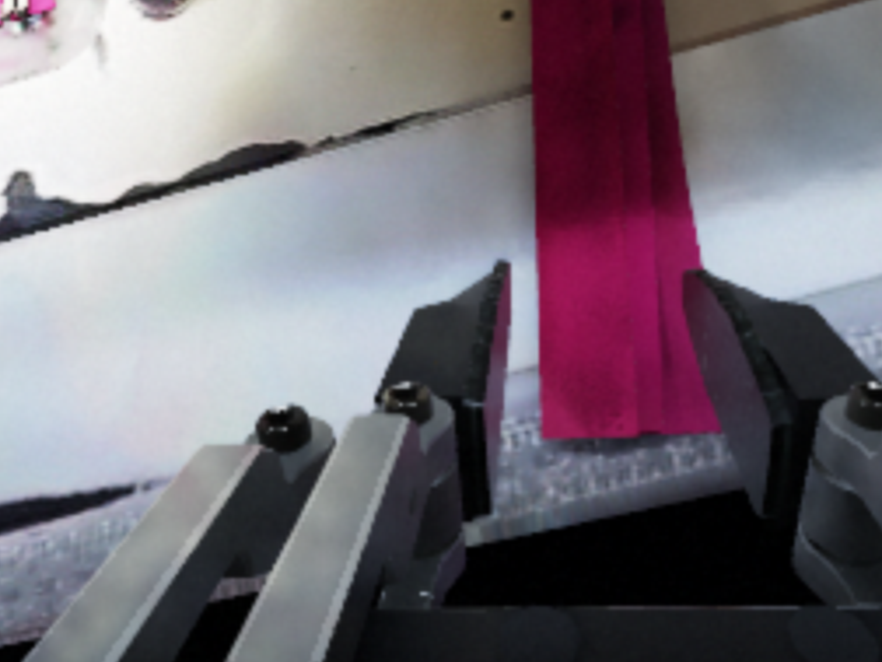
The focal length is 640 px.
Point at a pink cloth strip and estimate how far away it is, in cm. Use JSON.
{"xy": [586, 229], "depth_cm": 16.2}
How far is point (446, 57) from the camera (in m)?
0.191
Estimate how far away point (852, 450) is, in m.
0.067
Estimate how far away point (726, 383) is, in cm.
9.9
